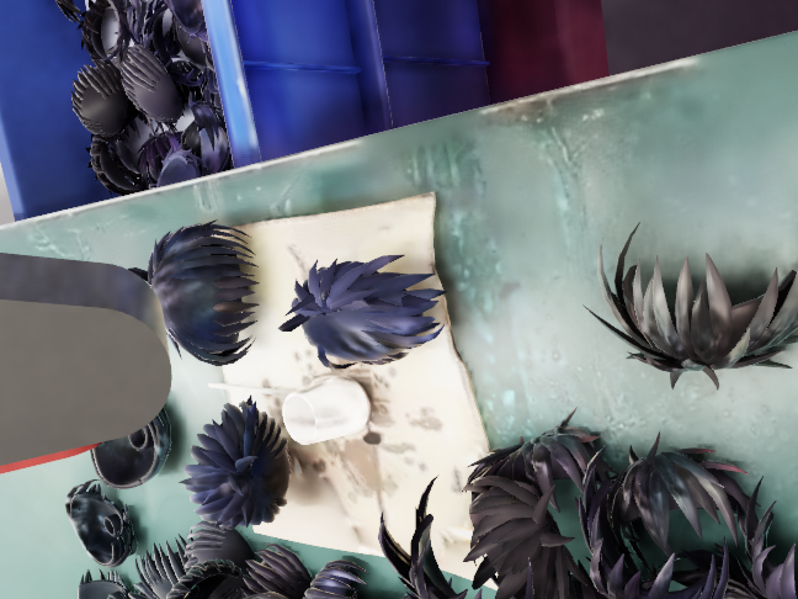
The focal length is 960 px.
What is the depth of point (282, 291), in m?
0.447
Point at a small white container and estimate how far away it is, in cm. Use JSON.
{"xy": [336, 417], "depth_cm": 41.4}
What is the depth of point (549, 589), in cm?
33.7
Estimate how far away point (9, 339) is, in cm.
16.7
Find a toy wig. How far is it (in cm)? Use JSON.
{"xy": [241, 472], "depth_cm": 43.2}
